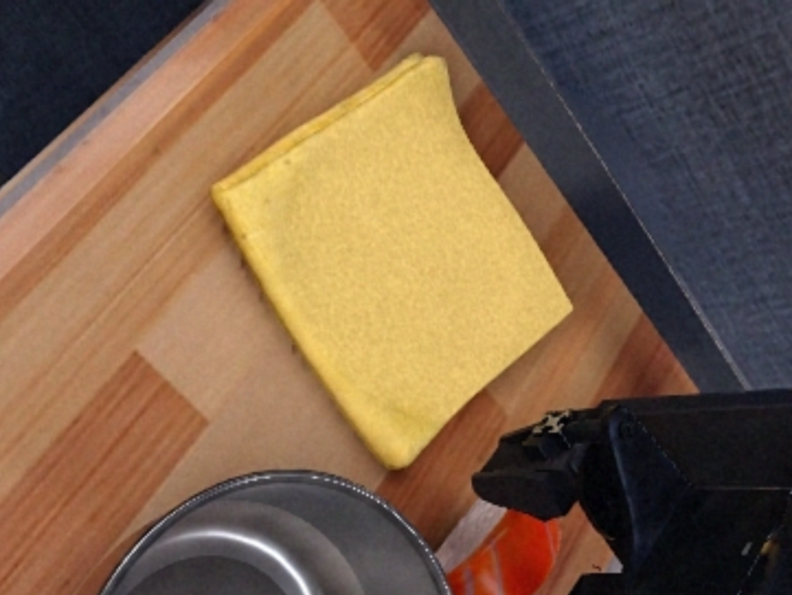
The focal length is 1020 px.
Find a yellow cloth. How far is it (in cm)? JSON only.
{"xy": [389, 308], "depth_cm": 33.0}
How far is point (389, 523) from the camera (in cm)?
27.7
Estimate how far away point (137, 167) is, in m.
0.28
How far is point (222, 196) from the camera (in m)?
0.29
